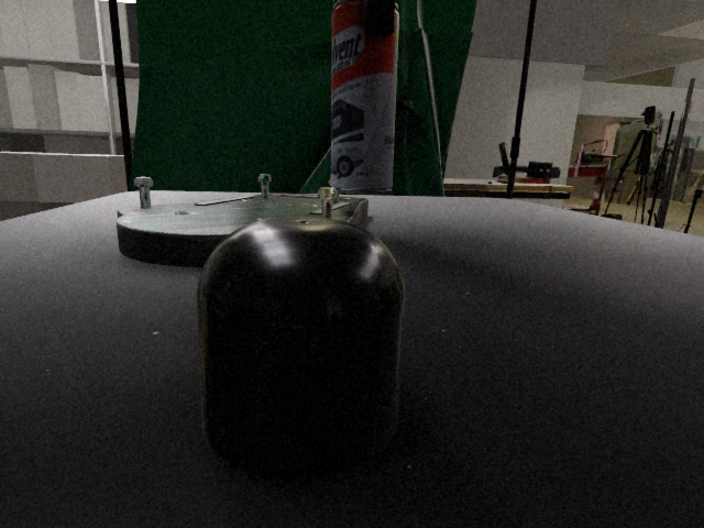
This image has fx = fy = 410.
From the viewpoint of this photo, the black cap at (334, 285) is 0.083 metres away.
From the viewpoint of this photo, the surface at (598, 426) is 0.112 metres away.
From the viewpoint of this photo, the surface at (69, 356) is 0.138 metres away.
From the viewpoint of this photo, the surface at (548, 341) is 0.163 metres away.
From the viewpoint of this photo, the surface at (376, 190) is 0.332 metres away.
